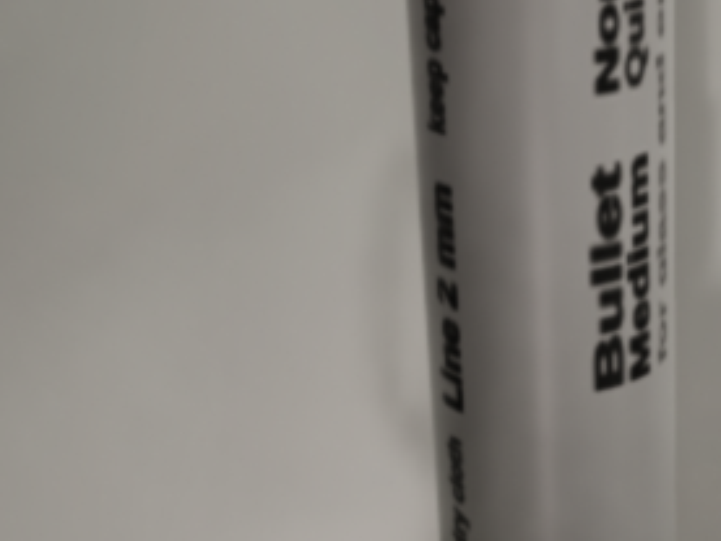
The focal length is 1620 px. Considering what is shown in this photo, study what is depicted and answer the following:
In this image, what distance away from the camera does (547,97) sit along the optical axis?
85mm

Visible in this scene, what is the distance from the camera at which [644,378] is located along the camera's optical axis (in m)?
0.09

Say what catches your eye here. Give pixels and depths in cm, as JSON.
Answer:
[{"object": "white pen", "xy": [586, 141], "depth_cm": 8.6}]

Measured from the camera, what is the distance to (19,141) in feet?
0.64

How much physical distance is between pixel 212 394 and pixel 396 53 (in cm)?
4.8

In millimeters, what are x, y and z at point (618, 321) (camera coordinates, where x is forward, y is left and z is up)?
(91, -14, -3)

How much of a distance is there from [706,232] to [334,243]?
0.04 metres

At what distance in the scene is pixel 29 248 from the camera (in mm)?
197

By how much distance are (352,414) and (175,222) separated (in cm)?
3.2

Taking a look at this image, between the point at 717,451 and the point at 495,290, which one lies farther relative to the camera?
the point at 717,451

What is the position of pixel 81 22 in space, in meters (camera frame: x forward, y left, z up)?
(0.189, 0.032, 0.028)

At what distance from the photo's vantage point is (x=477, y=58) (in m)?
0.09

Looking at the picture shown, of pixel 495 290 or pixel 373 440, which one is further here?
pixel 373 440

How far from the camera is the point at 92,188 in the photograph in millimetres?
195

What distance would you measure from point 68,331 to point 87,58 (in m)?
0.03

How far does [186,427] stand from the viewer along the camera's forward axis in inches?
7.99

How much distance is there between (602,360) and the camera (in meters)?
0.09
